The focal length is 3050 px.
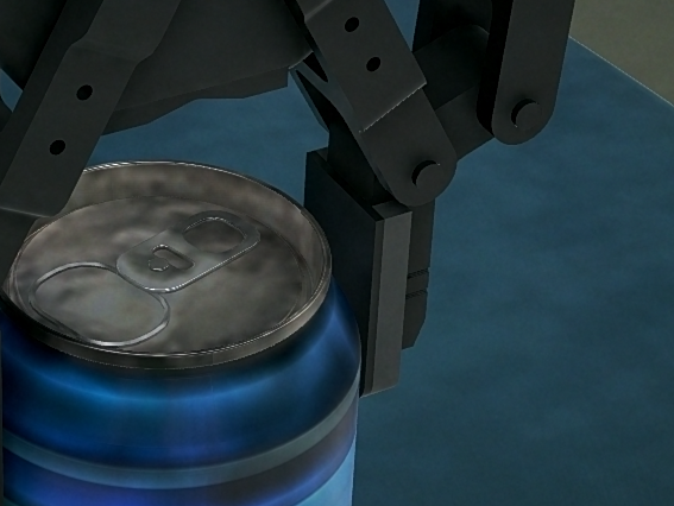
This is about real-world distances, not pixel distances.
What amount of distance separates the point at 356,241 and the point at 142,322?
0.134 ft

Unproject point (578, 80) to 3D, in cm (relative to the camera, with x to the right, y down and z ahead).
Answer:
(7.1, -5.1, 89.5)

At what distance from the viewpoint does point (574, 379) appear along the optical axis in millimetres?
774

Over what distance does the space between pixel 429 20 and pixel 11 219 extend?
0.086m

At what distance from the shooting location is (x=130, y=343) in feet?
1.508

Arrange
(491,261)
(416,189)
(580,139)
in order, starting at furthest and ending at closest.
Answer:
1. (580,139)
2. (491,261)
3. (416,189)

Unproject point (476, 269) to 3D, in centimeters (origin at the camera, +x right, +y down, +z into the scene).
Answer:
(3.7, 0.4, 81.2)

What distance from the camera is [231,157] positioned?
0.851 metres

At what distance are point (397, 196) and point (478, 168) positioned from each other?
14.90 inches

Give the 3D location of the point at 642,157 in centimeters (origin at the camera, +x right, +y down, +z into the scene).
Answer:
(8.6, -2.7, 86.2)

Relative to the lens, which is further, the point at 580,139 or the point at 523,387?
the point at 580,139

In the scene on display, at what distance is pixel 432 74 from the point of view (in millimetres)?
483

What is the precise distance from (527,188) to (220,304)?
15.10 inches

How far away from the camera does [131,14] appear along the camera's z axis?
42.0 cm

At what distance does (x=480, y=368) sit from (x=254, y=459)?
1.045 feet

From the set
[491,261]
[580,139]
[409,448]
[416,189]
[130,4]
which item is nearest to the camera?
[130,4]

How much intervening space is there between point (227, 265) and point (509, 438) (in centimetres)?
28.4

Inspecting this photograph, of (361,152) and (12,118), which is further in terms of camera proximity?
(361,152)

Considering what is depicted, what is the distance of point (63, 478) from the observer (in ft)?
1.512

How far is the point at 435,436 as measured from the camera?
0.752 m

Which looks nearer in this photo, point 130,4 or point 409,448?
point 130,4

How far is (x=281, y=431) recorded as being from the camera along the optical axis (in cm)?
46.2

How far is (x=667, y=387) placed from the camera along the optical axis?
77.3 cm
